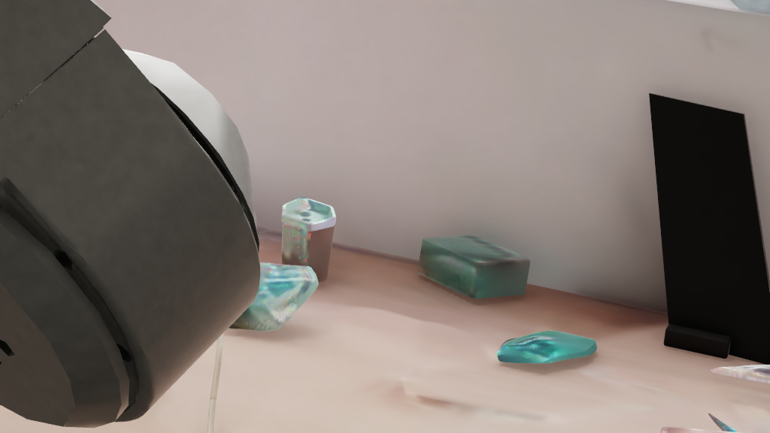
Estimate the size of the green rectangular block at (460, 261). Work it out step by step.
Real size ≈ 8.2 cm
Edge pixels: (421, 246), (526, 287)
Apparent size = sqrt((526 - 421)^2 + (287 - 246)^2) = 113 px
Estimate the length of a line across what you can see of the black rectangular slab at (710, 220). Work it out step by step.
Real size ≈ 17.4 cm
Edge pixels: (704, 104), (719, 357)
Apparent size = sqrt((719 - 704)^2 + (357 - 104)^2) = 253 px
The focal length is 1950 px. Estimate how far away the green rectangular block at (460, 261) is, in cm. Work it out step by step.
Distance = focal length * real size / apparent size = 1950 * 8.2 / 113 = 141.5 cm
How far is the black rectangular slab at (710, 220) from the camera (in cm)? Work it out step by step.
Distance = focal length * real size / apparent size = 1950 * 17.4 / 253 = 134.1 cm
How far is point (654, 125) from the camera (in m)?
1.346
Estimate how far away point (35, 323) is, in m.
0.574
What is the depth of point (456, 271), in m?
1.398
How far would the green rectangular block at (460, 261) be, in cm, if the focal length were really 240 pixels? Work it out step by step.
Distance = focal length * real size / apparent size = 240 * 8.2 / 113 = 17.4 cm
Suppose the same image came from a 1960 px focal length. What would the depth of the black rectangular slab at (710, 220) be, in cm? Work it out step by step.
Distance = focal length * real size / apparent size = 1960 * 17.4 / 253 = 134.8 cm
